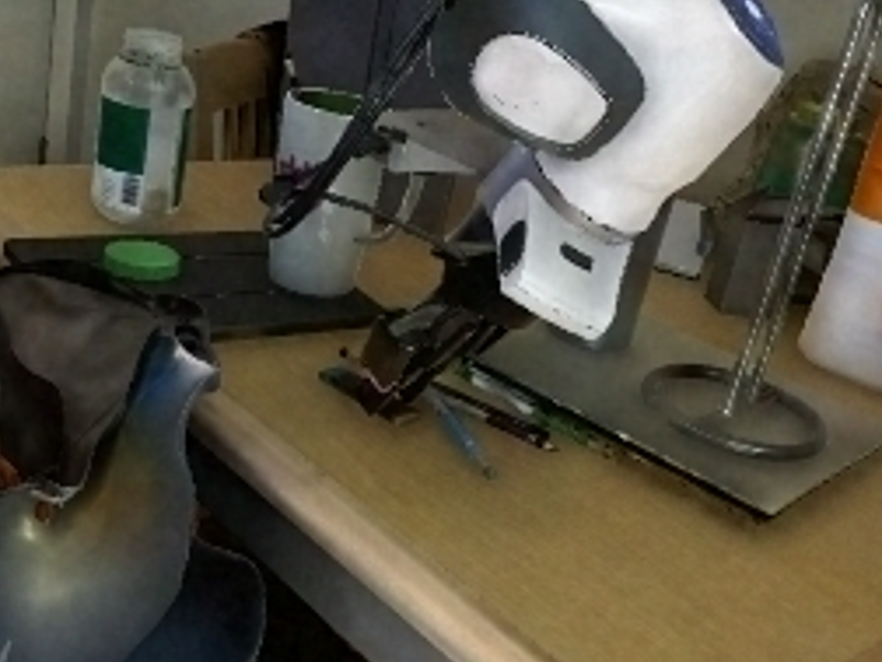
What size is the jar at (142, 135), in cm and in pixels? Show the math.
Real size ≈ 17.2 cm
Edge pixels: (133, 223), (155, 28)
Size in the image = sqrt((155 - 133)^2 + (223 - 28)^2) = 196 px
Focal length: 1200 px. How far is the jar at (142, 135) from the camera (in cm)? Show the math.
Depth = focal length * real size / size in the image = 1200 * 17.2 / 196 = 105.3 cm
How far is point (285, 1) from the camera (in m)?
2.135
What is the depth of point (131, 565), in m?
0.626
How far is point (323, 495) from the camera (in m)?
0.713
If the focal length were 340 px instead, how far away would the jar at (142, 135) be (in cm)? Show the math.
Depth = focal length * real size / size in the image = 340 * 17.2 / 196 = 29.8 cm
